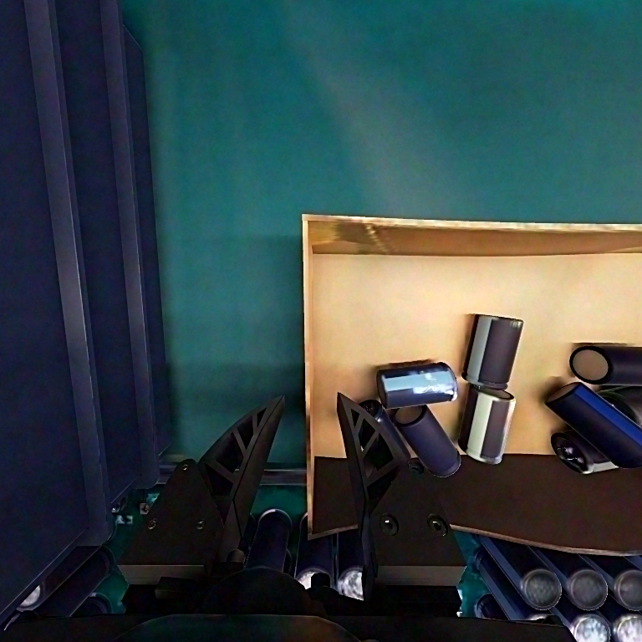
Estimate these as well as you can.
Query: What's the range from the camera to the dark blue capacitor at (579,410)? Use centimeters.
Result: 19.7
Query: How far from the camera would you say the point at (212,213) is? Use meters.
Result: 0.215
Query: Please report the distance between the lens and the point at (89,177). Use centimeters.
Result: 15.3
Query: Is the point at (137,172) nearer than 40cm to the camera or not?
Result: yep
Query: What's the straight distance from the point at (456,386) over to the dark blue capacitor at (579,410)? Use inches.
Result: 4.4
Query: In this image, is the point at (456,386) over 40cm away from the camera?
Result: nope
